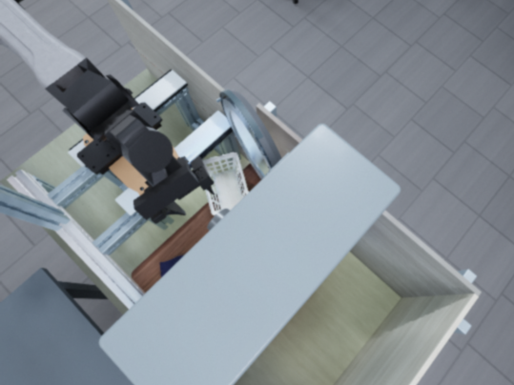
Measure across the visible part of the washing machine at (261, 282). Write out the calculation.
Actual size ≈ 14.2 cm
Edges: (209, 230), (294, 315)
Size in pixels = √((294 − 209)² + (315 − 230)²) = 120 px
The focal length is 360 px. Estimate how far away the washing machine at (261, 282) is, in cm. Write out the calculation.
Depth = focal length × actual size / size in pixels = 360 × 14.2 / 120 = 42.6 cm
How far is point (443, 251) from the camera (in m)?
1.813
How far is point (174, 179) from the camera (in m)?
0.501
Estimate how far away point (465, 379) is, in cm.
163.6
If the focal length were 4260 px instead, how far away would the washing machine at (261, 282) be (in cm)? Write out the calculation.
Depth = focal length × actual size / size in pixels = 4260 × 14.2 / 120 = 504.1 cm
